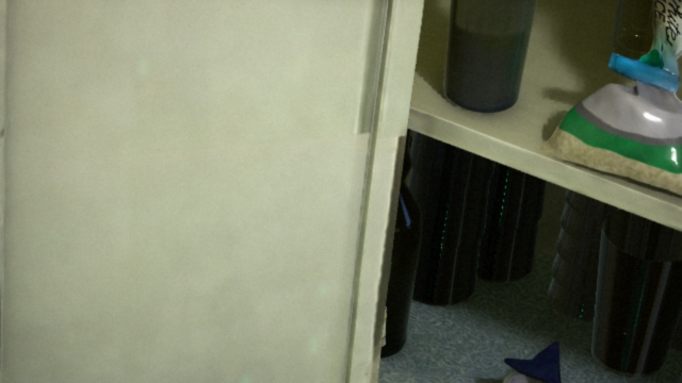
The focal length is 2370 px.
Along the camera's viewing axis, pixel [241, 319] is 1.9 m out.
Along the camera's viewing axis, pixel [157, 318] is 1.9 m out.
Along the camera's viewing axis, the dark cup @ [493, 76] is 1.9 m out.
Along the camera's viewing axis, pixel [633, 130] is 1.9 m out.
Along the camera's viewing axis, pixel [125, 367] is 1.9 m out.
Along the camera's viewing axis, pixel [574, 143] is 1.9 m out.
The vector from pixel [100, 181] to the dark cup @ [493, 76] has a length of 0.3 m.
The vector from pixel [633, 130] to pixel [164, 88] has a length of 0.4 m.
